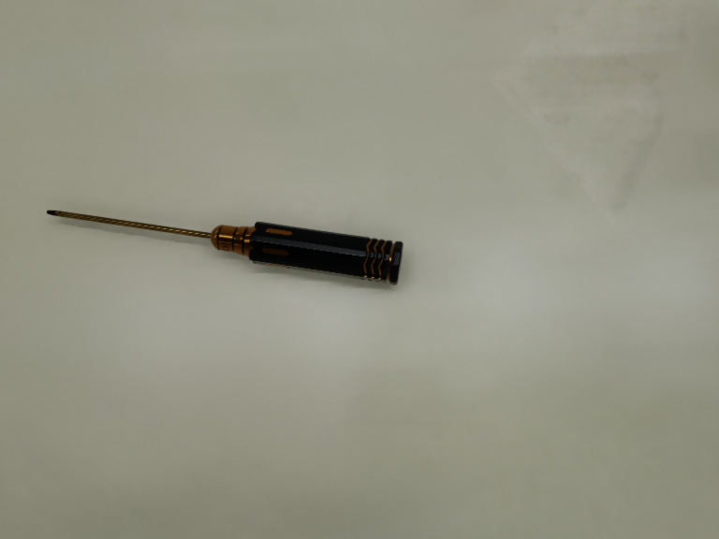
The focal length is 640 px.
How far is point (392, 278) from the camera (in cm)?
27.4
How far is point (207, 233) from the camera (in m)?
0.287
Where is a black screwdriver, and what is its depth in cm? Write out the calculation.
Location: (334, 249)
Opposite edges: (47, 213), (401, 263)
Span in pixels = √((401 − 47)² + (263 − 213)²) = 358 px
True span ≈ 16.4 cm
Depth = focal length × true span ÷ span in pixels = 640 × 16.4 ÷ 358 = 29.3 cm
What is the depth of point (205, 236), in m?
0.287
